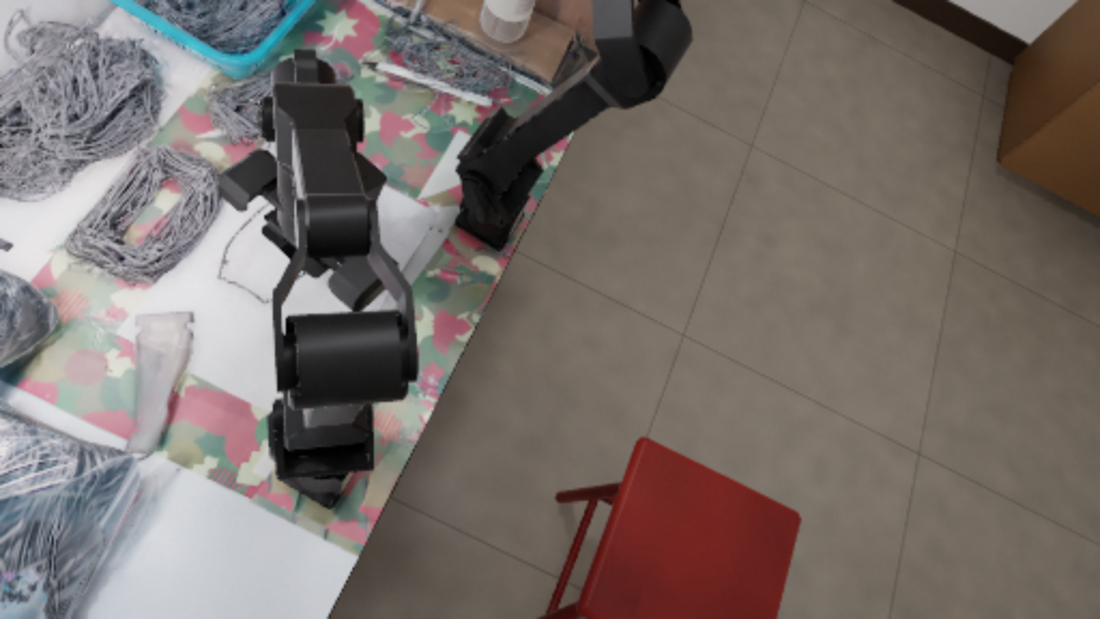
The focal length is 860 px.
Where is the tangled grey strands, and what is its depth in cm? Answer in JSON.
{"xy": [441, 56], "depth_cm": 110.8}
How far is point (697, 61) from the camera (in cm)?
228.0
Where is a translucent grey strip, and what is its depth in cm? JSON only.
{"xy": [172, 357], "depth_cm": 85.9}
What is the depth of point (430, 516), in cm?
160.1
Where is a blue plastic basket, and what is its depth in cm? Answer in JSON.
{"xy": [196, 46], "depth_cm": 94.5}
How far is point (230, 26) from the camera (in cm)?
102.9
